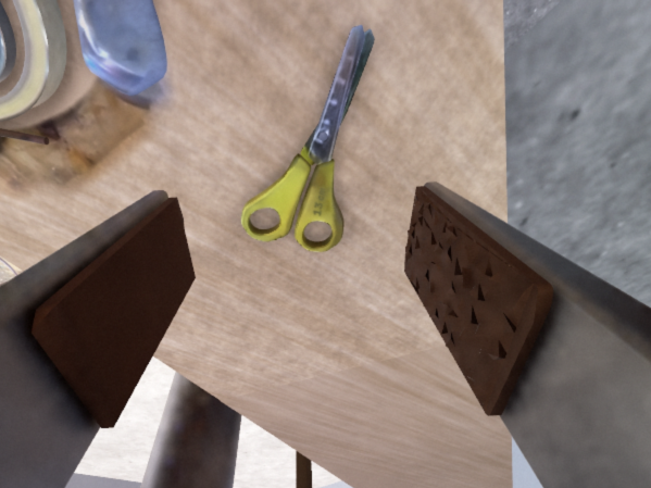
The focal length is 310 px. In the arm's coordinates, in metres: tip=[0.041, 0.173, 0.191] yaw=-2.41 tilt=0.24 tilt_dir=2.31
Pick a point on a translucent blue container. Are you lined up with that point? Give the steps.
Translucent blue container: at (124, 28)
Going straight down, the gripper lands at: (296, 109)
Gap right in the image: about -0.073 m
Gap up in the image: about 0.036 m
Image right, in the arm's axes = (cos(yaw), sin(yaw)) = (cos(-2.41), sin(-2.41)) = (-0.744, -0.668)
Image up, in the arm's axes = (-sin(yaw), cos(yaw)) = (0.668, -0.744)
Move = gap right * image right + gap up * image up = -0.073 * (-0.744, -0.668) + 0.036 * (0.668, -0.744) = (0.078, 0.022) m
Goal = tip + move = (0.041, 0.173) + (0.078, 0.022) = (0.119, 0.195) m
Length of the move = sqrt(0.078^2 + 0.022^2) = 0.081 m
Lined up (within 0.02 m)? 0.081 >= 0.02, so no
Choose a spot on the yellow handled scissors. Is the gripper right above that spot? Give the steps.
Yellow handled scissors: at (322, 149)
Going straight down, the gripper lands at: (296, 109)
Gap right in the image: about 0.014 m
Gap up in the image: about -0.020 m
Image right, in the arm's axes = (cos(yaw), sin(yaw)) = (cos(-2.41), sin(-2.41)) = (-0.744, -0.668)
Image up, in the arm's axes = (-sin(yaw), cos(yaw)) = (0.668, -0.744)
Move = gap right * image right + gap up * image up = 0.014 * (-0.744, -0.668) + (-0.020) * (0.668, -0.744) = (-0.024, 0.006) m
Goal = tip + move = (0.041, 0.173) + (-0.024, 0.006) = (0.017, 0.179) m
Length of the move = sqrt((-0.024)^2 + 0.006^2) = 0.025 m
Lined up (within 0.02 m)? 0.025 >= 0.02, so no
